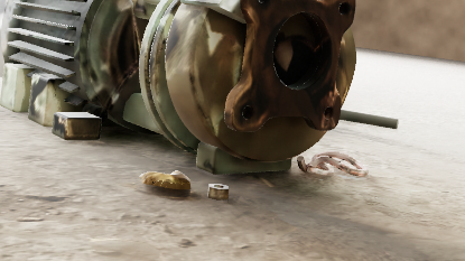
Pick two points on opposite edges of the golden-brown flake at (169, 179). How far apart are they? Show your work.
Physical span ≈ 4.9 cm
Endpoints: (141, 179), (189, 179)
Span in the image = 189 - 141 = 48 px
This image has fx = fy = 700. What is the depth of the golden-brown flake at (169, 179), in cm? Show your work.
Distance from the camera = focal length · physical span / span in the image = 700 · 4.9 / 48 = 71.5 cm
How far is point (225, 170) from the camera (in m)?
0.786
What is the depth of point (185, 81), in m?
0.732
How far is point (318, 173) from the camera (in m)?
0.832
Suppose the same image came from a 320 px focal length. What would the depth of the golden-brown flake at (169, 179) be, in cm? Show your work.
Distance from the camera = focal length · physical span / span in the image = 320 · 4.9 / 48 = 32.7 cm
